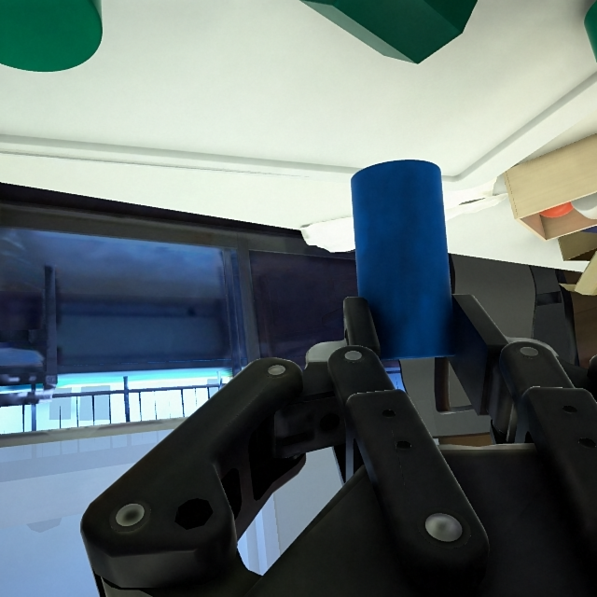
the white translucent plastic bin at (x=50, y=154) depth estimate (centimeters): 24.7
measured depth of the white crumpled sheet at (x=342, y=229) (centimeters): 68.8
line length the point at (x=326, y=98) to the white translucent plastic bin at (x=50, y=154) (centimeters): 13.5
